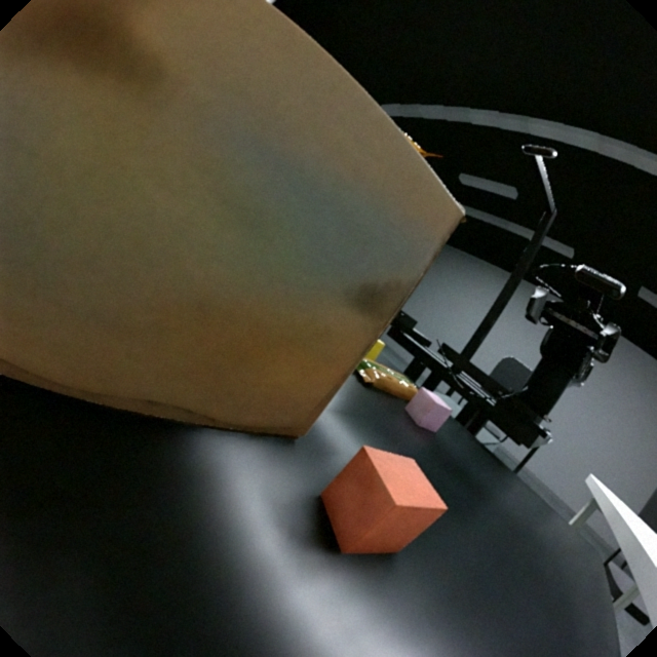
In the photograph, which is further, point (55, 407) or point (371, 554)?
point (371, 554)

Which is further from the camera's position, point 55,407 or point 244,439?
point 244,439

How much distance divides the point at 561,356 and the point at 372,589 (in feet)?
1.65

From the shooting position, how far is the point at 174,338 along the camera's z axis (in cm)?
9.2

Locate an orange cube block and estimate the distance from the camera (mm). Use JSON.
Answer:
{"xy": [372, 492], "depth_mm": 107}

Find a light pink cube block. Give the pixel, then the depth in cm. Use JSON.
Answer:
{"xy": [425, 406], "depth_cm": 32.4}

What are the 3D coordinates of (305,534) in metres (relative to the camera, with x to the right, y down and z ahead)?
(-0.009, 0.082, 0.102)

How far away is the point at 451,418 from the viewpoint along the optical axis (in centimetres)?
45.6

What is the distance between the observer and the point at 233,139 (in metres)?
0.07

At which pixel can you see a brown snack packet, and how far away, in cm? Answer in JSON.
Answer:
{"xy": [380, 376], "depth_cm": 35.3}

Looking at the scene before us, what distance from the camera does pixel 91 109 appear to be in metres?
0.05

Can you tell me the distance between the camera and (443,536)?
145 millimetres

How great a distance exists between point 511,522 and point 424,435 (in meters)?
0.13

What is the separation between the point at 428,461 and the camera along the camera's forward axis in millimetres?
242

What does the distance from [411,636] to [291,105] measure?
0.610 ft

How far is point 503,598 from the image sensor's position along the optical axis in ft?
0.34

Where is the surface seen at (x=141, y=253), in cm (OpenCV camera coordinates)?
(-5.3, -2.1, 7.3)

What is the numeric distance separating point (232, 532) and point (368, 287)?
0.351 ft

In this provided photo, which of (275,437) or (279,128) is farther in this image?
(275,437)

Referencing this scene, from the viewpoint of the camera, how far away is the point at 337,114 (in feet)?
0.26
